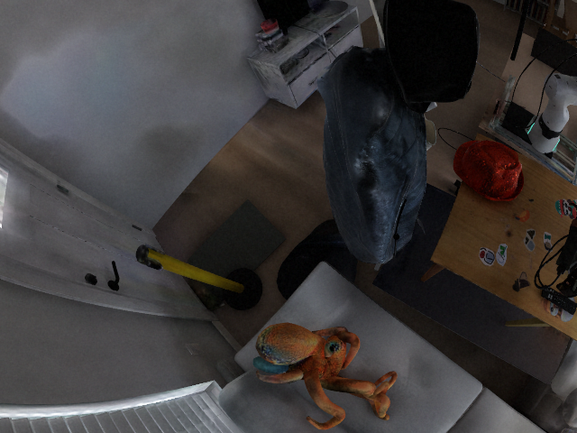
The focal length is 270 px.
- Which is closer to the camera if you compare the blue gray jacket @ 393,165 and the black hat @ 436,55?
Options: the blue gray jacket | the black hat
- the black hat
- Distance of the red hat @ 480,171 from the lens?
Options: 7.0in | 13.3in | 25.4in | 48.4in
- 25.4in
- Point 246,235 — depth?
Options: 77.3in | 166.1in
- 77.3in
